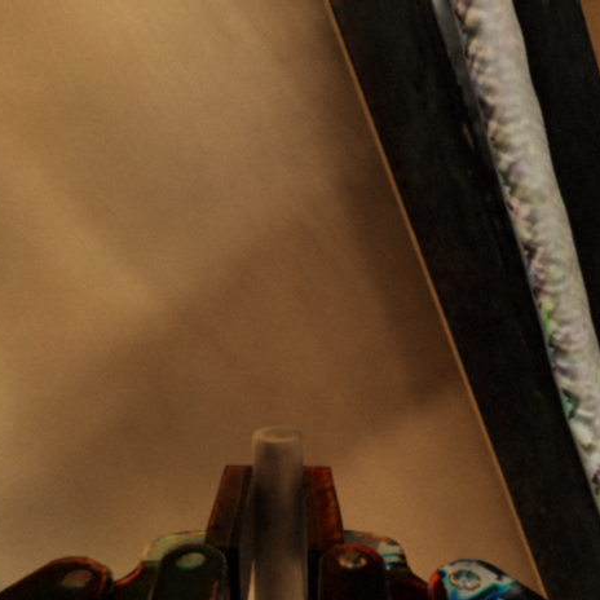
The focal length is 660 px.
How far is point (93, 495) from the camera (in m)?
0.272
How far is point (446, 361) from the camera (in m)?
0.268
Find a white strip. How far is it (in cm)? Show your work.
Location: (585, 414)
Edges: (538, 318), (588, 304)
Size in pixels = √((588 − 538)² + (318 − 304)²) = 52 px
True size ≈ 1.5 cm
Depth = focal length × true size ÷ size in pixels = 660 × 1.5 ÷ 52 = 19.0 cm
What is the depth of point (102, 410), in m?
0.264
